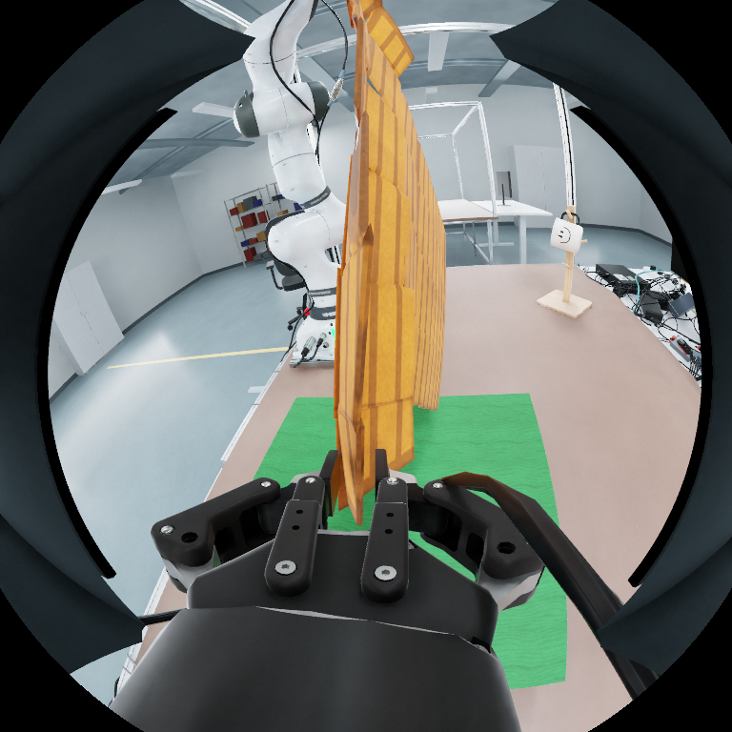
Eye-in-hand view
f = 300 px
At what distance from the camera does the point at x=630, y=446 appear?
Answer: about 38.8cm
I need to know if the white cup near x=571, y=234 is closer than 40cm to the camera.
Answer: no
How far does the camera sit from the wooden cup rack near x=571, y=309?
Answer: about 80.1cm
Can you tell how far the point at x=386, y=324 is from the camera?
Answer: about 20.3cm
